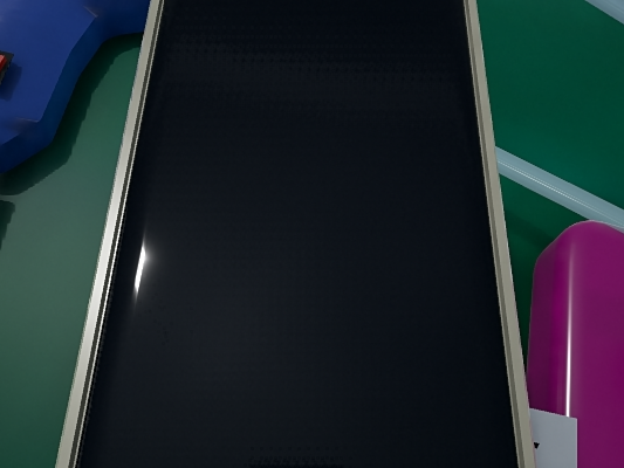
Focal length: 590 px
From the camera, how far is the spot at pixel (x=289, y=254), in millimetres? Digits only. 107
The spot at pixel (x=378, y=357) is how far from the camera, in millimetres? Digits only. 99
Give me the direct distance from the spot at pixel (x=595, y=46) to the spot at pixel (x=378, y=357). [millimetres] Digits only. 203
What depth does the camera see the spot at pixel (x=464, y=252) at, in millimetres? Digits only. 108
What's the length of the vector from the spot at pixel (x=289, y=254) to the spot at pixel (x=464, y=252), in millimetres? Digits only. 32
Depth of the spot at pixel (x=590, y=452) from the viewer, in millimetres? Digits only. 144
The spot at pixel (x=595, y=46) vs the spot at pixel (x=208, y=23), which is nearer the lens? spot at pixel (x=208, y=23)
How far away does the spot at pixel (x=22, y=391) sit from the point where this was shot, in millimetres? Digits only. 166
